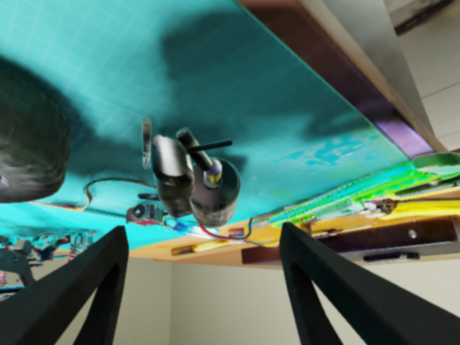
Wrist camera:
how far in front of the tool tip is the model car chassis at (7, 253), along the approach

7.3 cm.

The grey electric motor at (209, 198) — how far ahead of the fingertips along the approach axis?

2.6 cm.

tcp to the large green utility knife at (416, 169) along the approach axis, how far

4.8 cm.

In which direction and by how much should the end effector translate sideways to align with the servo at (144, 216)?

Left by 4.5 cm.

Relative to the gripper, is the large green utility knife on the left?

No.

Gripper frame: the large green utility knife's up/down offset from the tool axis?

Up by 0.3 cm.

What's the distance from my viewpoint to the servo at (144, 216)?

22.1 cm.

